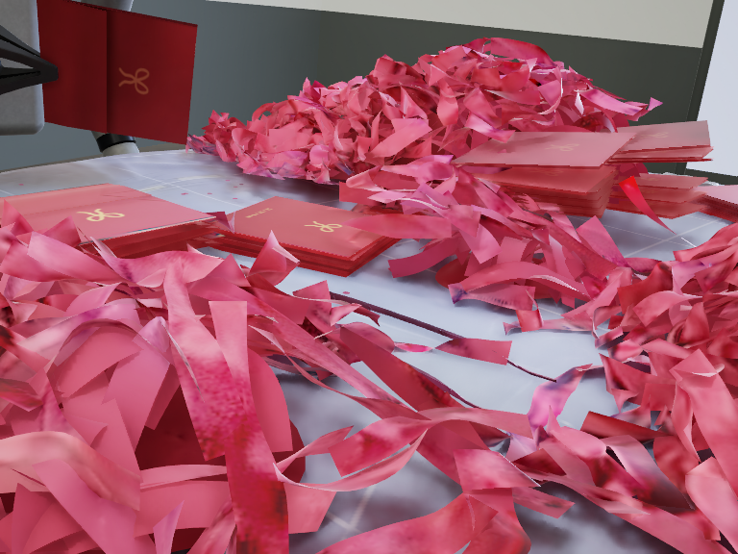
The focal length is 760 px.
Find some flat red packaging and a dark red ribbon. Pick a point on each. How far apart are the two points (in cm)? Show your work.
Flat red packaging: pixel (103, 81), depth: about 74.7 cm
Dark red ribbon: pixel (384, 312), depth: about 55.8 cm
Offset in the image plane: about 34.9 cm
Depth offset = 74.7 - 55.8 = 18.9 cm
Distance = sqrt(offset in the image plane^2 + depth offset^2) = sqrt(34.9^2 + 18.9^2) = 39.7 cm
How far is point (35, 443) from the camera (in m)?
0.267
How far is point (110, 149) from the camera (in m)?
1.310
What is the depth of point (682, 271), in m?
0.560
